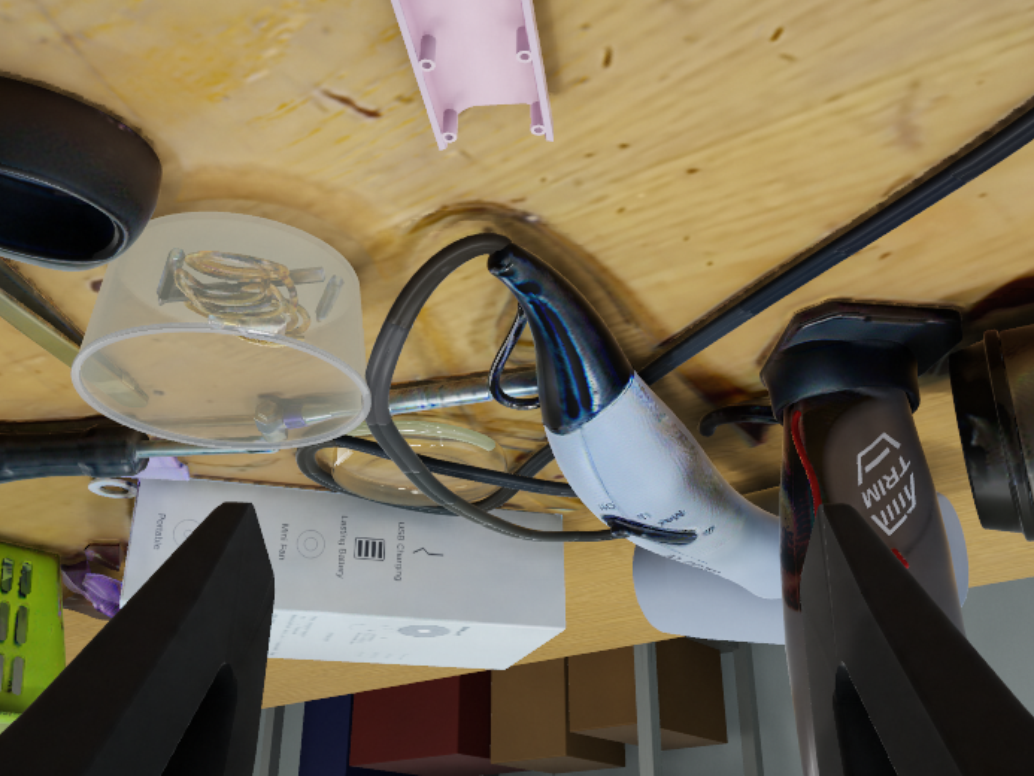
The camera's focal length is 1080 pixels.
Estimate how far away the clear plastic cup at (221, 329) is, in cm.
23.9
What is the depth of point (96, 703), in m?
0.08
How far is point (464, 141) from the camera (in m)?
0.23
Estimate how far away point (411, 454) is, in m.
0.29
